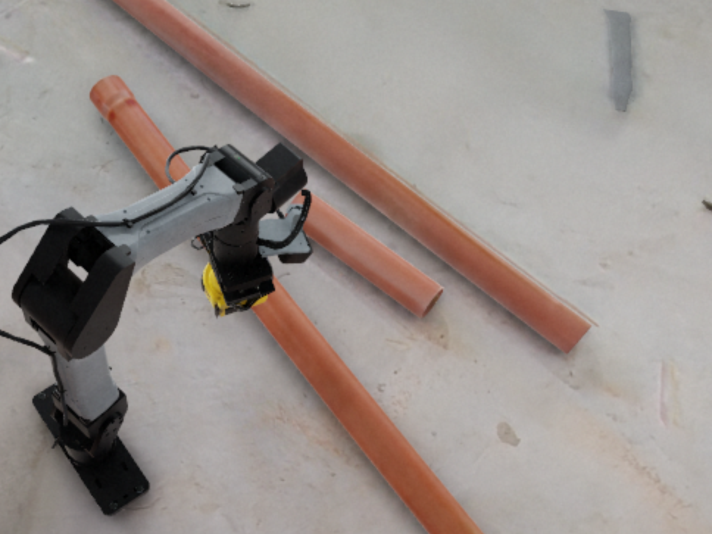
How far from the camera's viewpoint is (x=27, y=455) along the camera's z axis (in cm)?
128.8

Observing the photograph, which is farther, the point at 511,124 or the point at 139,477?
the point at 511,124

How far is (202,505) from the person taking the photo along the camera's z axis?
1284mm

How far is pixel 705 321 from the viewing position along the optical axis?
150.7 centimetres

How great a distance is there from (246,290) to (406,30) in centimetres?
70.0

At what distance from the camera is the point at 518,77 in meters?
1.699

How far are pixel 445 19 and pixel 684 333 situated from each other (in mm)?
689

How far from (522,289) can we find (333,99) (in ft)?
1.538

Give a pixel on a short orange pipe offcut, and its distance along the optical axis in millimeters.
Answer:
(356, 241), 1439 millimeters

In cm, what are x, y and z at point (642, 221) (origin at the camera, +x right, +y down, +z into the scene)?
(46.1, -7.3, 158.3)

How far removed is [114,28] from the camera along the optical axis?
1653 mm

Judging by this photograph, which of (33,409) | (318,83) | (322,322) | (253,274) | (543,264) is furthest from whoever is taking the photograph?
(318,83)

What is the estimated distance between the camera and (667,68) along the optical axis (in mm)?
1746

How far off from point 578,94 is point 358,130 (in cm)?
39.8

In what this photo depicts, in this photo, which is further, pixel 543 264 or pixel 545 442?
pixel 543 264

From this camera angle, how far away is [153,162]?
1.469 meters

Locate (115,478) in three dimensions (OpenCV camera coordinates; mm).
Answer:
(-317, 279, 1260)

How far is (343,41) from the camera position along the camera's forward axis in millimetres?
1694

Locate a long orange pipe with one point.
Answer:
(356, 174)
